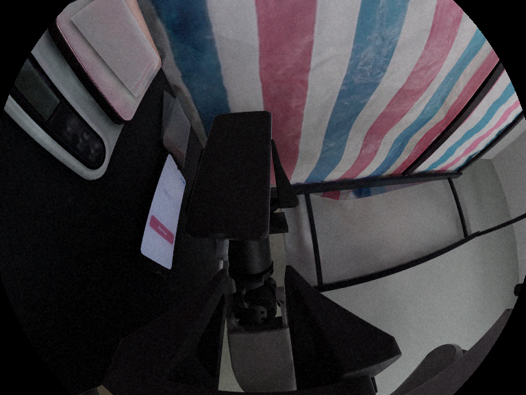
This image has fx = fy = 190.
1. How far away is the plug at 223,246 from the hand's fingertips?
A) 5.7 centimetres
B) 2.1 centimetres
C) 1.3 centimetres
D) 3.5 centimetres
A
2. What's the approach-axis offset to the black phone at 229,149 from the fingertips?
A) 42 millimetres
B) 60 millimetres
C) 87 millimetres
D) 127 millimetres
D
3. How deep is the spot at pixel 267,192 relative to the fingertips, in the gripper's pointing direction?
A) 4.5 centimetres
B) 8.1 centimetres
B
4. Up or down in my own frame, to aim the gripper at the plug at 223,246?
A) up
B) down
B
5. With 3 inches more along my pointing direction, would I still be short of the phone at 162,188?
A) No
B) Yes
B
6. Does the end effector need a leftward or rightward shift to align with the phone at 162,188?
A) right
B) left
B
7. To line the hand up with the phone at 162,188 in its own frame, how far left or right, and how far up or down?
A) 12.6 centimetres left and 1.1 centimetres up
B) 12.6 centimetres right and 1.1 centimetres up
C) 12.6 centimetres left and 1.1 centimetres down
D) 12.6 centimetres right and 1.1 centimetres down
A
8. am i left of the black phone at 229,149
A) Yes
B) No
B
